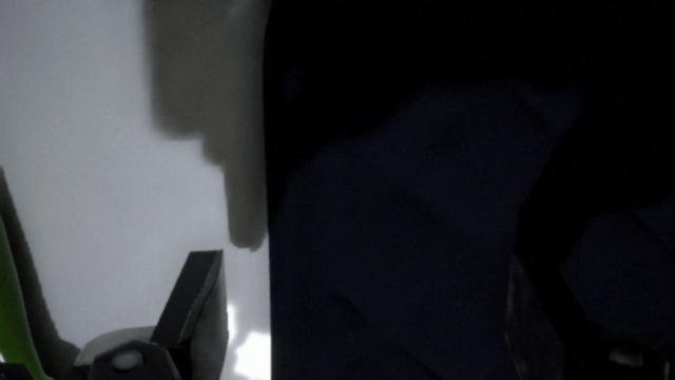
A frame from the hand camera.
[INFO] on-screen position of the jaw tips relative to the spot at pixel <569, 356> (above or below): above
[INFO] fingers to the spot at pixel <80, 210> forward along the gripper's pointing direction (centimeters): 1.4
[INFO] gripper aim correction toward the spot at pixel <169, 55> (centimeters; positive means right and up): (-4.2, 4.5)
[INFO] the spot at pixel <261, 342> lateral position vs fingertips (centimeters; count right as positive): -2.5
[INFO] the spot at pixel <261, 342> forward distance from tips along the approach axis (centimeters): 1.3
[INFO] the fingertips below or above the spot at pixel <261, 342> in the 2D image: above
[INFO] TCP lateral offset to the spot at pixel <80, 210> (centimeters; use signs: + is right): -6.4
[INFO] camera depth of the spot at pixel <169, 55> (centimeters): 16.5
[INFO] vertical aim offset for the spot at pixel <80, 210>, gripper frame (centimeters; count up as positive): 1.0
